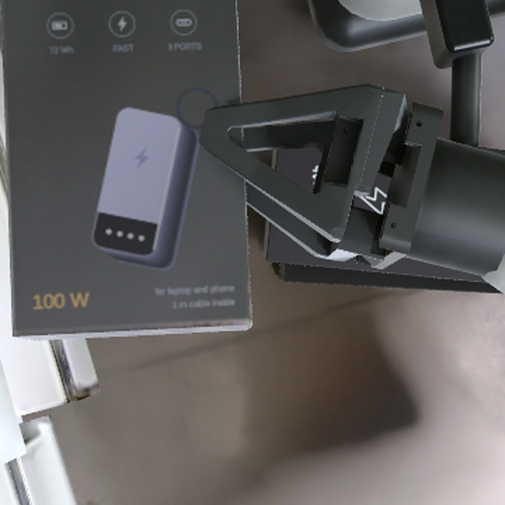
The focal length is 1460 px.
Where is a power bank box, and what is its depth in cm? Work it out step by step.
Location: (103, 167)
Edges: (7, 170), (222, 163)
Size in the image = sqrt((222 - 7)**2 + (170 - 163)**2) = 215 px
Real size ~ 9.0 cm
Depth = focal length * real size / size in the image = 1460 * 9.0 / 215 = 61.1 cm
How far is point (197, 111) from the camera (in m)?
0.627
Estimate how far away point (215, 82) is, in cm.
62.9
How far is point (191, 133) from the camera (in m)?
0.625
